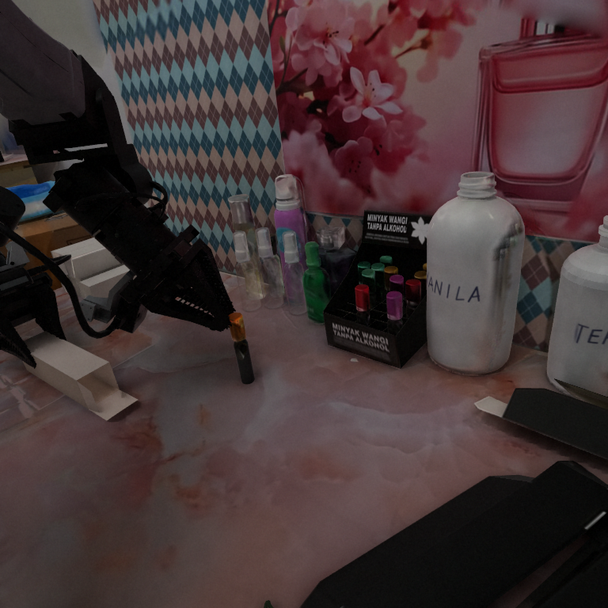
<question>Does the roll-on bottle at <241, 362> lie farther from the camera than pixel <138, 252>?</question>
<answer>yep</answer>
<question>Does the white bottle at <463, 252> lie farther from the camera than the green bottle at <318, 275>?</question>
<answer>nope</answer>
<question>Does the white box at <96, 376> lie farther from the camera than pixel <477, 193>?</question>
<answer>yep</answer>
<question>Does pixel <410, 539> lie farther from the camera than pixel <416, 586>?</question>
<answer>yep</answer>
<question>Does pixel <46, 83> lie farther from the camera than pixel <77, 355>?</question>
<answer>nope</answer>
